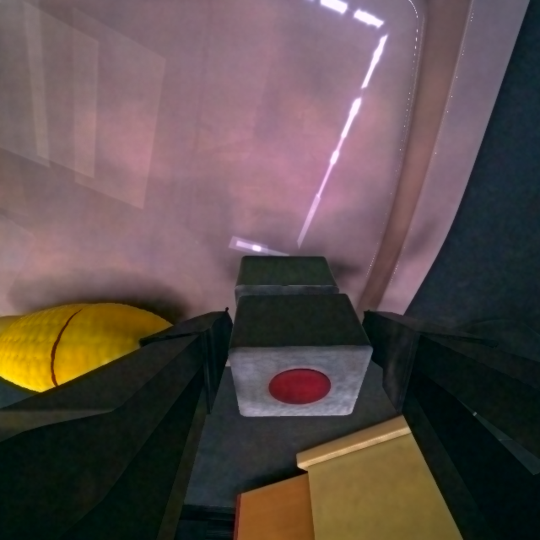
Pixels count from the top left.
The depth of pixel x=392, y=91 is 6.5 cm.
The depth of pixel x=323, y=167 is 7.6 cm.
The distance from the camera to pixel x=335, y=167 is 7.6 cm.
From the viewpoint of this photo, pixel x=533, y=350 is 10.0 cm away.
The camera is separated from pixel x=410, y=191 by 7.4 cm.
